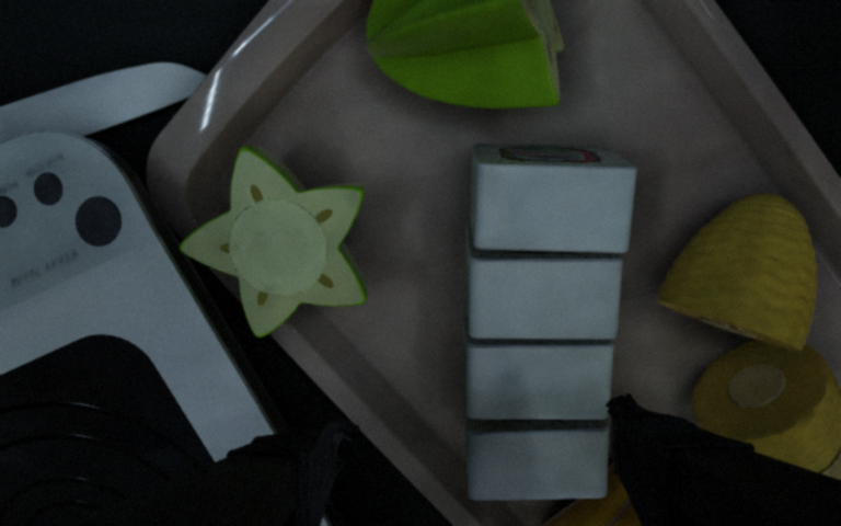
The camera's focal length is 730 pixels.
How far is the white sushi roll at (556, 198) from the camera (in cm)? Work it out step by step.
True size ≈ 3.9 cm
Endpoints: (470, 196), (633, 200)
Size in pixels = √((633 − 470)² + (200 − 196)²) = 163 px
Distance from the camera = focal length × true size ÷ size in pixels = 730 × 3.9 ÷ 163 = 17.5 cm
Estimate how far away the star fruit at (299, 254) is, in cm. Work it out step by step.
True size ≈ 4.1 cm
Endpoints: (229, 210), (367, 296)
Size in pixels = √((367 − 229)² + (296 − 210)²) = 163 px
Distance from the camera = focal length × true size ÷ size in pixels = 730 × 4.1 ÷ 163 = 18.4 cm
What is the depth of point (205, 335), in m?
0.192
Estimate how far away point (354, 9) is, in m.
0.192
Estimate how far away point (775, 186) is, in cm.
20.6
